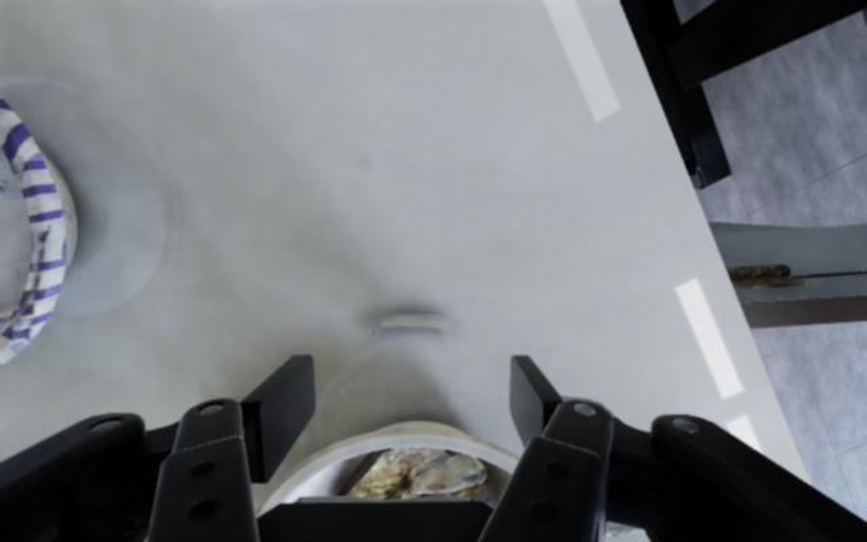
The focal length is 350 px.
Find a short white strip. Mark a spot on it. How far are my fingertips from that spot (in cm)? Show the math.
Where the fingertips would meet: pixel (412, 373), depth ≈ 13.2 cm
Short white strip: pixel (445, 324), depth ≈ 17.9 cm
Forward = object depth − fingertip depth = 17.9 − 13.2 = 4.7 cm
Right of the fingertips ≈ 1.4 cm
Down from the fingertips ≈ -1.2 cm
Total distance = √(forward² + right² + down²) = √(4.7² + 1.4² + (-1.2)²) = 5.0 cm
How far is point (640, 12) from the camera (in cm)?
79.7
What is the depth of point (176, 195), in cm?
17.8
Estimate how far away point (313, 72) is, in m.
0.168
